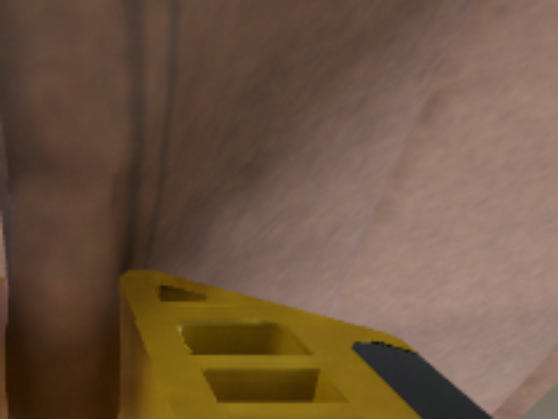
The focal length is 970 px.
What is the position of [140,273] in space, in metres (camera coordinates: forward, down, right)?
(0.115, 0.008, -0.016)

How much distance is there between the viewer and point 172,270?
0.139 m

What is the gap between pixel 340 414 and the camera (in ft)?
0.260

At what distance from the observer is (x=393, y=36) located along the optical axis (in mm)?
133

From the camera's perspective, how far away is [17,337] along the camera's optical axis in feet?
0.314

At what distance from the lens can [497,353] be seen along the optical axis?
0.862ft

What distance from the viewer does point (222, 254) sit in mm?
153

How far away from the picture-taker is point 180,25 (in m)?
0.092

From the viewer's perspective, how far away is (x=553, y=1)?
0.146 m

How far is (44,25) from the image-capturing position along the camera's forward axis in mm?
83

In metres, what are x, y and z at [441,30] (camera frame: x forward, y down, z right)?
(0.141, -0.024, 0.021)
